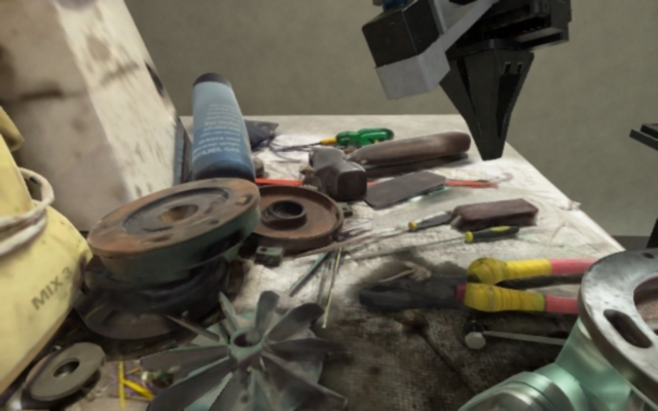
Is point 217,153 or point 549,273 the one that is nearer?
point 549,273

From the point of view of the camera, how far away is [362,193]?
43.7 cm

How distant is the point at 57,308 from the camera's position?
0.844ft

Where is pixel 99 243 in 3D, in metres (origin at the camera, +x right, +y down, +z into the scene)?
(-0.152, 0.025, 0.273)

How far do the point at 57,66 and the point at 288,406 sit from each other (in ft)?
1.032

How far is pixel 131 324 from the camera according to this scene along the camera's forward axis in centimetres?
25.3

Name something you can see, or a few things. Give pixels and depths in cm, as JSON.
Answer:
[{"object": "fan impeller", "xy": [232, 349], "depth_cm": 22.4}, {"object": "pliers", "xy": [478, 272], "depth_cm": 29.1}, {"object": "blue gas canister", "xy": [216, 129], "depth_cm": 44.3}, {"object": "rusty round flange", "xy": [139, 226], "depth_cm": 29.8}, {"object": "needle file", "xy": [427, 222], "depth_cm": 37.9}, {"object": "brown block", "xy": [512, 209], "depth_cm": 38.4}]

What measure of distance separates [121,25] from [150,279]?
279 millimetres

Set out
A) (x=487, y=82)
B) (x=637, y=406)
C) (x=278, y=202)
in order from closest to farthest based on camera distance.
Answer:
(x=637, y=406) → (x=487, y=82) → (x=278, y=202)

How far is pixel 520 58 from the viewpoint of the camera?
28.9cm

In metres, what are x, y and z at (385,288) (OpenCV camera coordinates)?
(0.039, 0.058, 0.290)

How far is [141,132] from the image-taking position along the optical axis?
1.311ft

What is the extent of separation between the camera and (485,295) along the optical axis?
0.270m

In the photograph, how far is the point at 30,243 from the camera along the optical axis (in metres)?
0.252

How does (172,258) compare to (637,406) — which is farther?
(172,258)

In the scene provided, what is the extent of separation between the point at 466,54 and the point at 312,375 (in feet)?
0.733

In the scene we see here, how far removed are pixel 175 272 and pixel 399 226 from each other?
19.6cm

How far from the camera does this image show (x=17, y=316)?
0.228m
